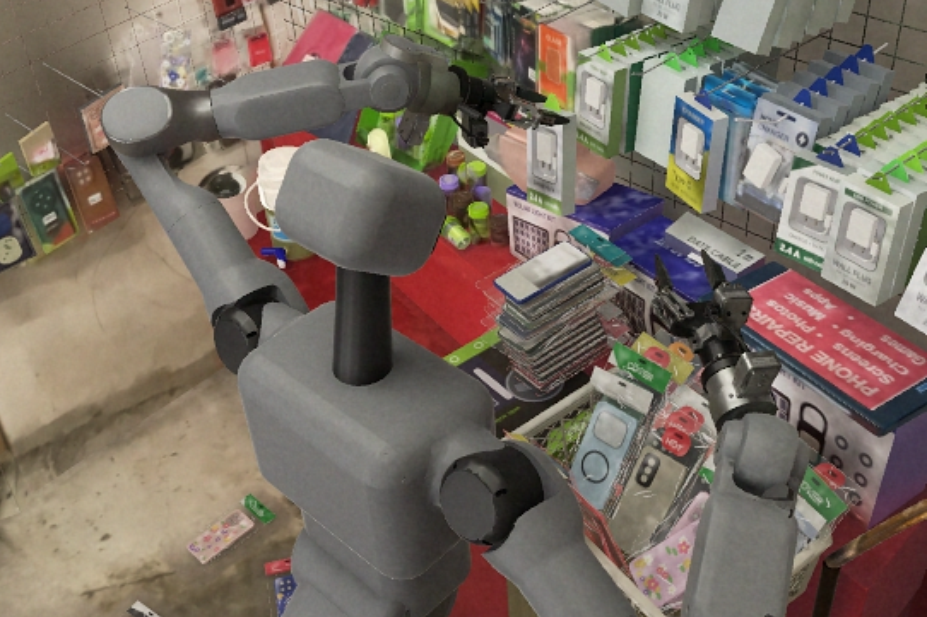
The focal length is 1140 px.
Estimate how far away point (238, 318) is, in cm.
148.5
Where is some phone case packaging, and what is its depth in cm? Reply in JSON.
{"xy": [604, 293], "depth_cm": 188.5}
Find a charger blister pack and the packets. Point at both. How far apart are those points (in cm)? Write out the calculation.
Charger blister pack: pixel (758, 161), depth ~ 165.7 cm
Packets: pixel (654, 368), depth ~ 172.7 cm
Difference in the image plane ~ 33.6 cm
Depth difference = 172.7 - 165.7 = 7.0 cm
Distance = sqrt(difference in the image plane**2 + depth difference**2) = sqrt(33.6**2 + 7.0**2) = 34.3 cm
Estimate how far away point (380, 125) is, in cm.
256.8
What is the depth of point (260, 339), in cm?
147.5
